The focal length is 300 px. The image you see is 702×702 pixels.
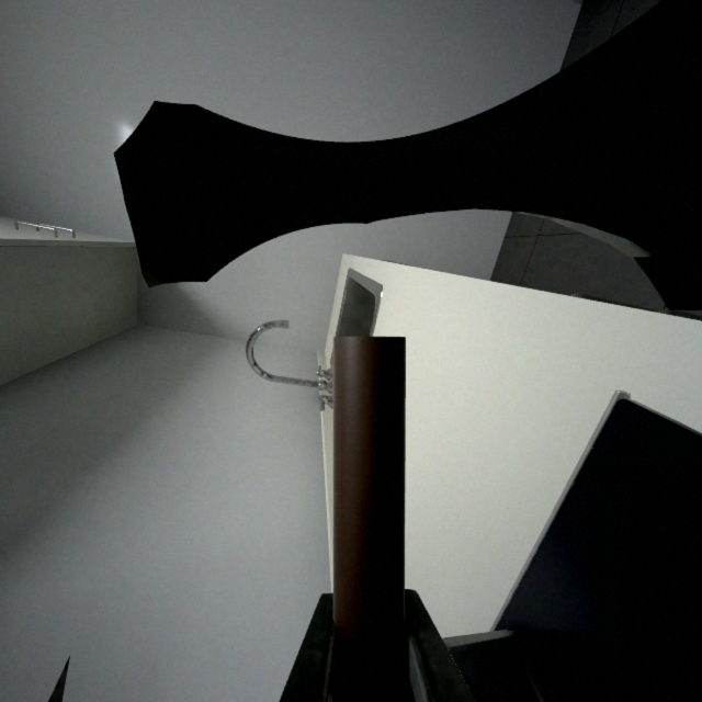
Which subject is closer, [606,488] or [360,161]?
[360,161]

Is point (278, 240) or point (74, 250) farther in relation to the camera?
point (278, 240)

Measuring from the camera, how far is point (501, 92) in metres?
1.352

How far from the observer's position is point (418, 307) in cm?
41.5

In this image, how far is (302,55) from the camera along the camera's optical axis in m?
1.224

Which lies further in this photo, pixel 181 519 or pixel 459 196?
pixel 181 519

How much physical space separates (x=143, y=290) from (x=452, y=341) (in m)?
1.582

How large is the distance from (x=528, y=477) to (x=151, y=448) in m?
0.802

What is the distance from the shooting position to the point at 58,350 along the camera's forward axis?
1012 mm

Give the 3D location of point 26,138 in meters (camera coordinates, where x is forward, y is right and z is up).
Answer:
(1.202, -1.283, 0.840)

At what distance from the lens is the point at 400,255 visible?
1525 mm

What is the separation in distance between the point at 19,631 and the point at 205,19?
179.3cm

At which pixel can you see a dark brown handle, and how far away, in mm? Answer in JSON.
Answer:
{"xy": [373, 408], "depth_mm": 67}

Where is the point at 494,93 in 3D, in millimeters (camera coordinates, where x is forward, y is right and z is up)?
(1350, 636, 1143)

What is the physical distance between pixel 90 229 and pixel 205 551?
4.871 feet

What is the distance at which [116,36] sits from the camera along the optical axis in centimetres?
113.9

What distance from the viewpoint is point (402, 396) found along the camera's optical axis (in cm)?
7.1

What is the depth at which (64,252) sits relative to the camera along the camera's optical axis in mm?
972
